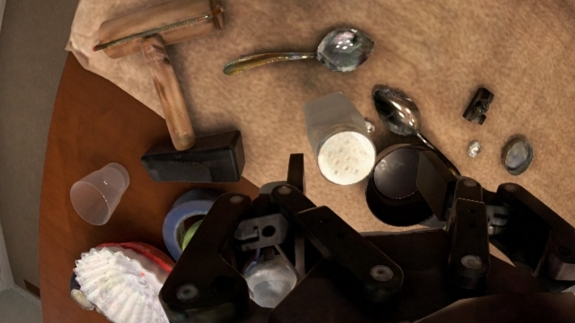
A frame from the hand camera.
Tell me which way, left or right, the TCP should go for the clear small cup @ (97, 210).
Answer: Left, as far as I can tell.
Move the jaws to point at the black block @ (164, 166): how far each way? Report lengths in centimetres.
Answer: 16.4 centimetres to the left and 4.8 centimetres down.
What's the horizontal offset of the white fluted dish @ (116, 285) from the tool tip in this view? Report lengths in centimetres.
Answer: For the white fluted dish @ (116, 285): 28.5 centimetres to the left.
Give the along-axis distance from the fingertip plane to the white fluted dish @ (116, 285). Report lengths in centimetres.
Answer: 10.6 centimetres or so.
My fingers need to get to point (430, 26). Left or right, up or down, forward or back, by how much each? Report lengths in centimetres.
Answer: 9.3 centimetres to the right, 8.2 centimetres up and 14.0 centimetres forward to reach point (430, 26).
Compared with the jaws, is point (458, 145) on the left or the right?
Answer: Right, judging by the image.
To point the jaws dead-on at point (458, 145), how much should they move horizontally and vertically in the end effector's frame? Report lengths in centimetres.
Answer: Aligning the claw with point (458, 145) in gripper coordinates takes 14.0 centimetres to the right and 4.2 centimetres down.
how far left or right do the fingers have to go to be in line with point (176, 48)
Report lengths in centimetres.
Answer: 15.2 centimetres to the left or so.
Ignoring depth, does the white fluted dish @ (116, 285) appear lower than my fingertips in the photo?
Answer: Yes.
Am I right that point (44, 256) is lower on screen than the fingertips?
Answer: Yes.
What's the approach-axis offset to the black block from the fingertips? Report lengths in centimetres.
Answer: 10.3 centimetres along the approach axis.
